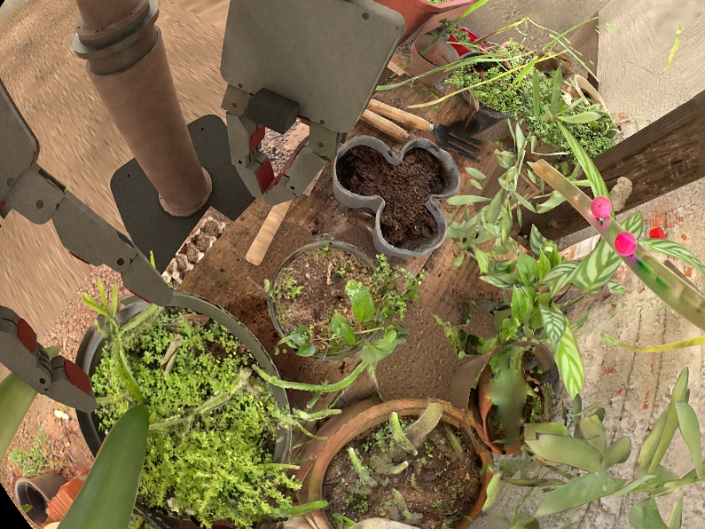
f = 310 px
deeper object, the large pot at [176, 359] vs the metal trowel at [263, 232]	The metal trowel
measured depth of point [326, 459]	323 millimeters
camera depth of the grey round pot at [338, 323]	287 millimeters
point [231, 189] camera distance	965 millimeters
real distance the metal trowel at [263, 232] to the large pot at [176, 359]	208 millimeters
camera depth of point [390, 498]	350 millimeters
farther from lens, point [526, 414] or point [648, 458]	Point [526, 414]
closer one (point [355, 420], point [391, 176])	Point [355, 420]
